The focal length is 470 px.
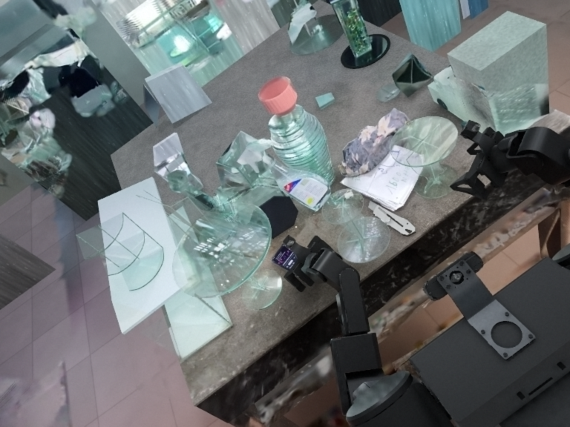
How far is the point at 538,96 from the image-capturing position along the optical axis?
1.19 m

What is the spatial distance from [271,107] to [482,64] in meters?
0.55

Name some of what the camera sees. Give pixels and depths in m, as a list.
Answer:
- pale green stepped block (516, 85): 1.132 m
- clear spray bottle (288, 181): 1.357 m
- glass corner shelf (122, 250): 1.250 m
- dark based glass ornament (360, 41): 1.758 m
- dark green angular wedge (405, 77): 1.503 m
- ribbed green container (311, 156): 1.337 m

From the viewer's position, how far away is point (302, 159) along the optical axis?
4.384 ft

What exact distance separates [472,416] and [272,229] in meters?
0.86

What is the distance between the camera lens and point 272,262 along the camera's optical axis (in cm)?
136.8

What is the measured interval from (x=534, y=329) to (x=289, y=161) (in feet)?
2.76

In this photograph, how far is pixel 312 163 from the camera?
135.9 cm

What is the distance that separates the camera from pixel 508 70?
3.585 ft

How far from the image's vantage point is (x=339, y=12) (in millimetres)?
1660

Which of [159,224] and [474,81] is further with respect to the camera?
[159,224]

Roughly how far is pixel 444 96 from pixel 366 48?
0.55 m

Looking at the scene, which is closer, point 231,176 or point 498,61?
point 498,61

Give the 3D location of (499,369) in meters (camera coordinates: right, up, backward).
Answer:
(0.291, -0.211, -0.631)

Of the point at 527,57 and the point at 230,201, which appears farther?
the point at 230,201

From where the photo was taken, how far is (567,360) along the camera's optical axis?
66.1 cm

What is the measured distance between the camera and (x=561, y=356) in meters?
0.64

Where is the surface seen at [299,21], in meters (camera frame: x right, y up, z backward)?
(0.061, 0.804, -1.954)
